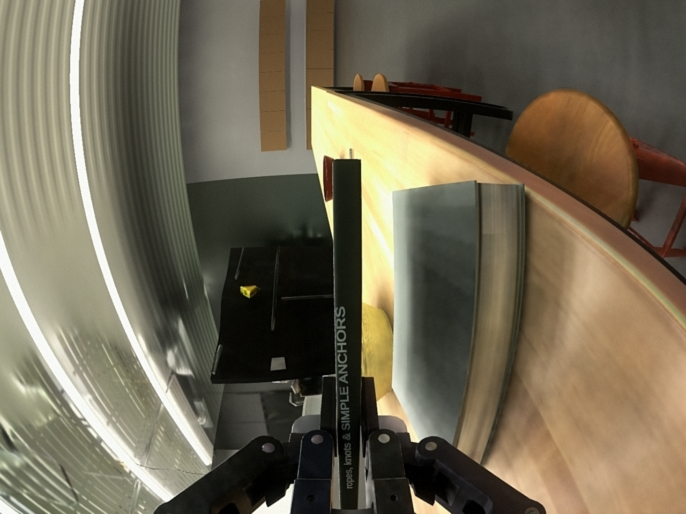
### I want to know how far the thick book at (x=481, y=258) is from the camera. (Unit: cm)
Depth: 14.5 cm.

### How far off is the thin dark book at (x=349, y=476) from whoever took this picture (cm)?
Looks like 11.8 cm.

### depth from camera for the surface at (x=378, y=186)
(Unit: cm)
46.2 cm, roughly.

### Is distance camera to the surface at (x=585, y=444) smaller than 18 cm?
yep

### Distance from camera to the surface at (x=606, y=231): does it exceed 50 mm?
yep

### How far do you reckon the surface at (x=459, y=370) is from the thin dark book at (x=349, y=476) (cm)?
Approximately 8.9 cm.

